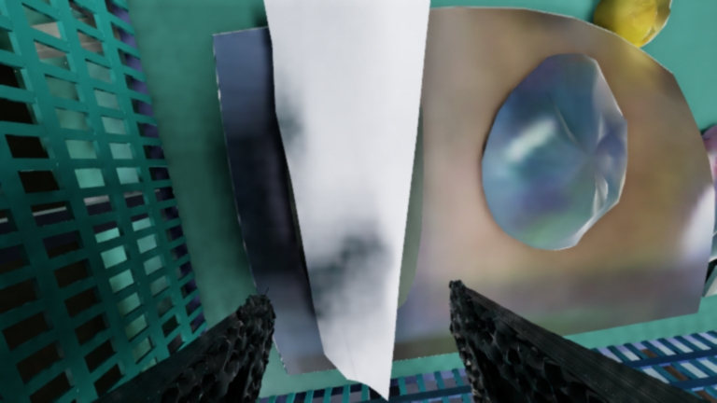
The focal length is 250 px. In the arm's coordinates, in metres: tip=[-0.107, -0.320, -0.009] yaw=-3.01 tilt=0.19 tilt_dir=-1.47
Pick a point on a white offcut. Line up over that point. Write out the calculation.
White offcut: at (351, 153)
Going straight down, the gripper lands at: (357, 262)
Gap right in the image ≈ 0.000 m
Gap up in the image ≈ 0.055 m
Image right, in the arm's axes = (cos(yaw), sin(yaw)) = (cos(-3.01), sin(-3.01)) = (-0.991, -0.131)
Image up, in the arm's axes = (-sin(yaw), cos(yaw)) = (0.131, -0.991)
Move = gap right × image right + gap up × image up = 0.000 × (-0.991, -0.131) + 0.055 × (0.131, -0.991) = (0.007, -0.055) m
Target = tip + move = (-0.107, -0.320) + (0.007, -0.055) = (-0.100, -0.375) m
Length of the move = √(0.007² + (-0.055)²) = 0.055 m
Lined up before moving (within 0.02 m)? 0.055 ≥ 0.02, so no
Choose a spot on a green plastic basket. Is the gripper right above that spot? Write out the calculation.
Green plastic basket: at (209, 237)
Going straight down, the gripper lands at: (357, 262)
Gap right in the image ≈ -0.104 m
Gap up in the image ≈ 0.001 m
Image right, in the arm's axes = (cos(yaw), sin(yaw)) = (cos(-3.01), sin(-3.01)) = (-0.991, -0.131)
Image up, in the arm's axes = (-sin(yaw), cos(yaw)) = (0.131, -0.991)
Move = gap right × image right + gap up × image up = -0.104 × (-0.991, -0.131) + 0.001 × (0.131, -0.991) = (0.103, 0.013) m
Target = tip + move = (-0.107, -0.320) + (0.103, 0.013) = (-0.004, -0.307) m
Length of the move = √(0.103² + 0.013²) = 0.104 m
Lined up (within 0.02 m)? 0.104 ≥ 0.02, so no
